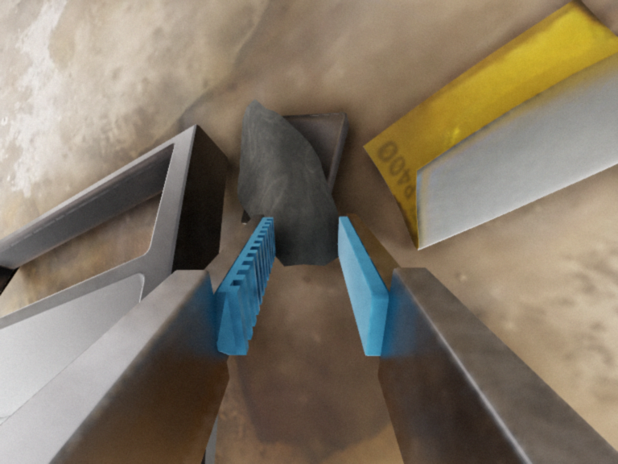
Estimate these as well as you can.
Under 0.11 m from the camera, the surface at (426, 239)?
Yes.
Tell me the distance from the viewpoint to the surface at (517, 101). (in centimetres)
I'd estimate 9.9 cm.
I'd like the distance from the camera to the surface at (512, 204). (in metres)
Somewhere near 0.084 m.
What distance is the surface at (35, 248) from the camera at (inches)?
6.7 in from the camera.
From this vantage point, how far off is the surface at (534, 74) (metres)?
Its depth is about 0.098 m.
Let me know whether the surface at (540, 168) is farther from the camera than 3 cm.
Yes.
